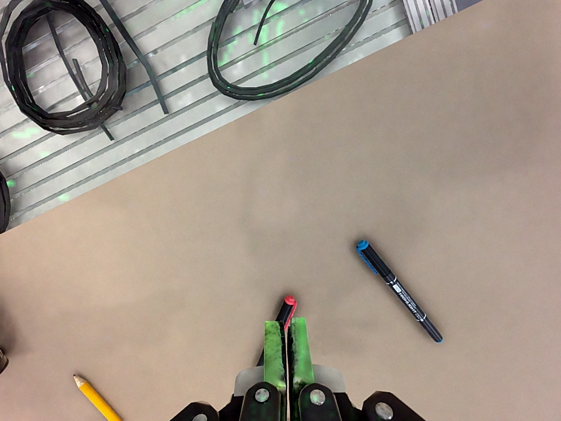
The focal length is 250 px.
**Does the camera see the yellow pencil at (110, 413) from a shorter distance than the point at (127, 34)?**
Yes.

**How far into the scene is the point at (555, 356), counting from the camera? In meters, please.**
0.255 meters.

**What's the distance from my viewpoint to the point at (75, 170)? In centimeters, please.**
36.1 centimeters.

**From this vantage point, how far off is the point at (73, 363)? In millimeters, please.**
261 millimeters.

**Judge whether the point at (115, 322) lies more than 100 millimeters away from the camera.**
Yes.

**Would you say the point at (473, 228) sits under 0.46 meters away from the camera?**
Yes.

